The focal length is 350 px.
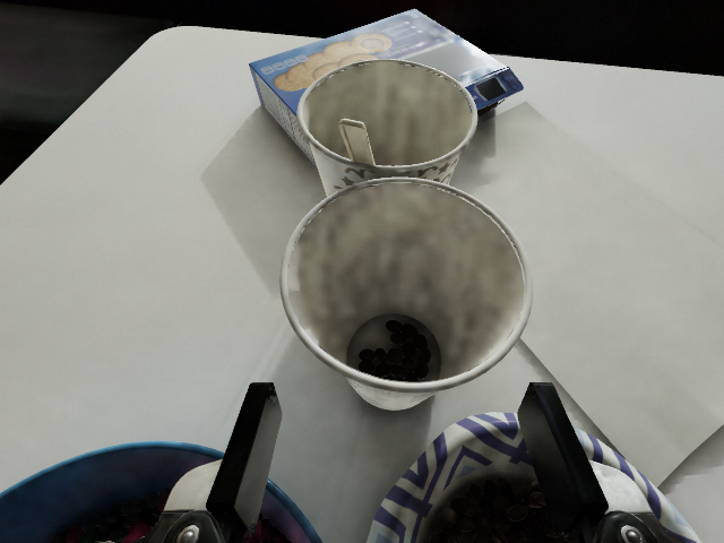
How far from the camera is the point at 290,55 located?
1.113 ft

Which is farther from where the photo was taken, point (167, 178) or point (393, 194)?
point (167, 178)

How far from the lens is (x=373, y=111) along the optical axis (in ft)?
0.713

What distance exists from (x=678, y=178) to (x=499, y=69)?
186 mm

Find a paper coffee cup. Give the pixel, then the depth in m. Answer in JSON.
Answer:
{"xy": [356, 259], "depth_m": 0.179}

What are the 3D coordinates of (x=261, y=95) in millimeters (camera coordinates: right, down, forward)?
(-97, -172, 349)

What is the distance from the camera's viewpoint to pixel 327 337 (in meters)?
0.174

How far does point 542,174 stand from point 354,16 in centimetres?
82.4

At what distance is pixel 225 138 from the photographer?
0.341 m

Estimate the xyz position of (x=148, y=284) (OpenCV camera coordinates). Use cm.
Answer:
(-15.2, 0.9, 25.9)

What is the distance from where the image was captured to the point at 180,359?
22.9 centimetres

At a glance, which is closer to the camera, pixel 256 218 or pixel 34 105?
pixel 256 218

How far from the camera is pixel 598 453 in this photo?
159mm

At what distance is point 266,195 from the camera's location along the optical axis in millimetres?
301

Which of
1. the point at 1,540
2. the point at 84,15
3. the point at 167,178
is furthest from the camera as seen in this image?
the point at 84,15

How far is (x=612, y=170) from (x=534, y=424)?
29.0 cm

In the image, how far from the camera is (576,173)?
299 mm

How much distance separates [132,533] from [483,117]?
0.395 meters

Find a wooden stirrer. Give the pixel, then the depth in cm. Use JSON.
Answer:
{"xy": [353, 137], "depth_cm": 12.9}
